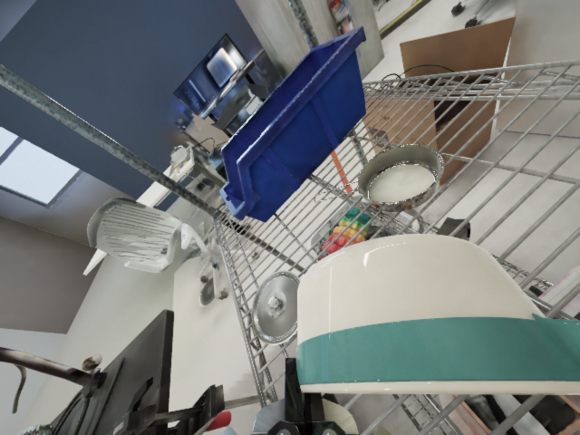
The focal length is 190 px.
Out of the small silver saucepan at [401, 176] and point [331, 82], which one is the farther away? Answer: point [331, 82]
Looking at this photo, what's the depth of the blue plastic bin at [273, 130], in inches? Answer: about 11.5 inches
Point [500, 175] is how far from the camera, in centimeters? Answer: about 82.0 centimeters
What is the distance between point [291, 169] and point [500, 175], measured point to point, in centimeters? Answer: about 103.3 centimeters
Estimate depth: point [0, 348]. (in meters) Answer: about 0.310 meters
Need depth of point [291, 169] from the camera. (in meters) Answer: about 0.355 meters
